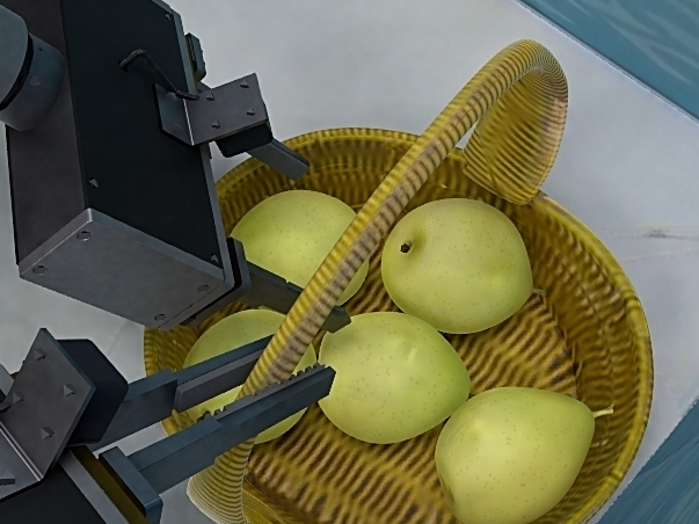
Width of the pale yellow pear at <463, 263> please.
a) 2 cm b) 4 cm c) 8 cm d) 16 cm
-> c
